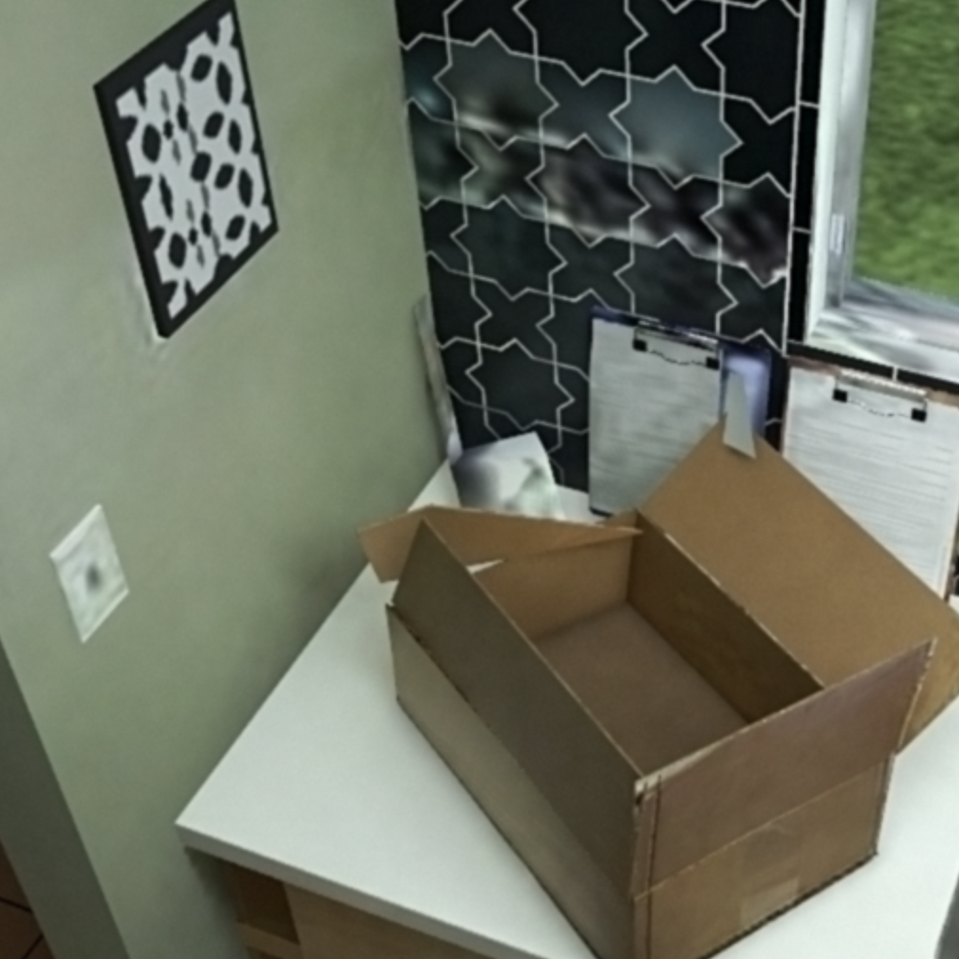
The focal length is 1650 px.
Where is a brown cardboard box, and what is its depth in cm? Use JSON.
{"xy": [690, 787], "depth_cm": 147.7}
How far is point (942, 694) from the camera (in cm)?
166.4
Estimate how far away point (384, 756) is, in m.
1.86
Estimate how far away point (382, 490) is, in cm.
207.7
